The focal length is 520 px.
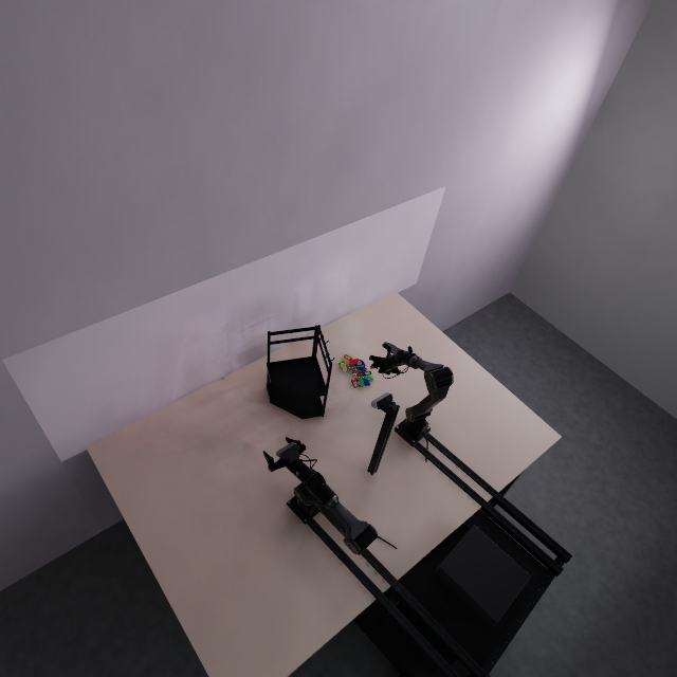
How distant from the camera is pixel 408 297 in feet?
10.212

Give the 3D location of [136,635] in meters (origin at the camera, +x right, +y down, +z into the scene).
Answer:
(-0.907, 1.335, 2.336)

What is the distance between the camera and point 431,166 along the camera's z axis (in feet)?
7.817

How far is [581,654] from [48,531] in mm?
2556

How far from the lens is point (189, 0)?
1.278 m

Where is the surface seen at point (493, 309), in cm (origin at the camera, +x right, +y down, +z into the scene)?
(121.0, -22.7, 405.3)

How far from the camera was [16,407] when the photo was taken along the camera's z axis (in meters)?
1.757

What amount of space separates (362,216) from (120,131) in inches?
45.08

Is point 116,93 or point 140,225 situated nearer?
point 116,93

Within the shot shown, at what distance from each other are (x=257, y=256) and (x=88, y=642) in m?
1.863

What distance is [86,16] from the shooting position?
116.3cm

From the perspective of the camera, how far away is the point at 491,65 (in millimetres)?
2184

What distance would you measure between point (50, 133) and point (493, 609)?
199.1cm

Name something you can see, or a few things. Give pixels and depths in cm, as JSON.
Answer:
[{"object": "black rack", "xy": [304, 396], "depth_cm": 218.3}]

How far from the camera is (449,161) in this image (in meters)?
2.448

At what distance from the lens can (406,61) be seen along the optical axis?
1.868 metres

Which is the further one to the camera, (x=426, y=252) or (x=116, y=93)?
(x=426, y=252)

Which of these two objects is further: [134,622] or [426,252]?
[426,252]
